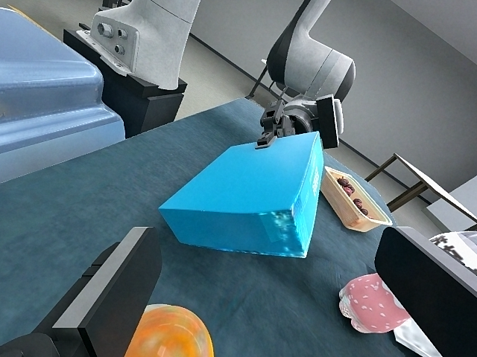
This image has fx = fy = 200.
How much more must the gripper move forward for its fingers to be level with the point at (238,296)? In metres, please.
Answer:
0.091
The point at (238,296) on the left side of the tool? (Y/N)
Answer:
Y
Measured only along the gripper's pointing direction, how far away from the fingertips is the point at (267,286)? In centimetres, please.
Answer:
11.6
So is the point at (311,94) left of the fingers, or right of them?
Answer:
right
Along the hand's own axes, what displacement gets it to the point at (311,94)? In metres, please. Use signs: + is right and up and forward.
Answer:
0.139, 0.059, 0.385
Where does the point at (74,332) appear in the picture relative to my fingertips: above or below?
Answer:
below
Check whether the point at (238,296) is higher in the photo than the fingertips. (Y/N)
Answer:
N
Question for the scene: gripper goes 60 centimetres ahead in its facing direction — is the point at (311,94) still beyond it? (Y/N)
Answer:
N
